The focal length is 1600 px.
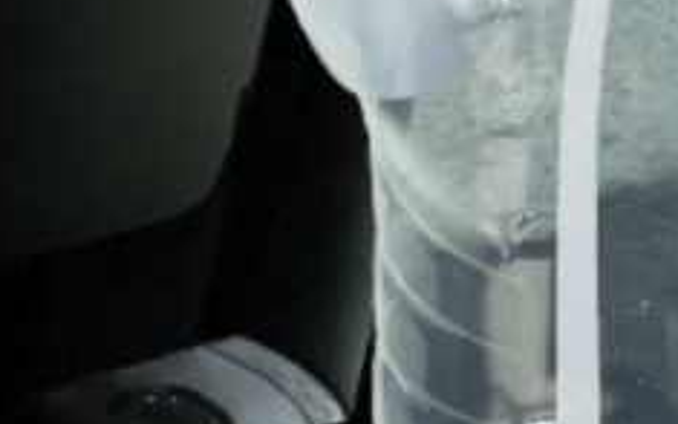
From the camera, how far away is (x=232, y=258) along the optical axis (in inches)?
9.85

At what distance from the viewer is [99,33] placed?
12.12 inches

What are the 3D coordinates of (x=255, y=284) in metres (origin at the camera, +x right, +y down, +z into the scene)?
(-0.013, 0.011, 0.246)

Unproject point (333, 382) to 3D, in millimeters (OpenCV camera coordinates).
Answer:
(-1, 27, 257)

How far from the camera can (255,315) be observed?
244 mm

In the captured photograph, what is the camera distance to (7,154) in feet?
0.904

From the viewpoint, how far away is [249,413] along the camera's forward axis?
263 mm

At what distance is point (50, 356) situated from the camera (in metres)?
0.260

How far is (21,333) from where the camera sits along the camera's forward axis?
266 mm

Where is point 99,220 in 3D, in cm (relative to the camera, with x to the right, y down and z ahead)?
(-4.3, 0.1, 29.4)

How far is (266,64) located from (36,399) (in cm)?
6.6

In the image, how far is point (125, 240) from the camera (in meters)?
0.265

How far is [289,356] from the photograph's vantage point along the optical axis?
24.8 cm
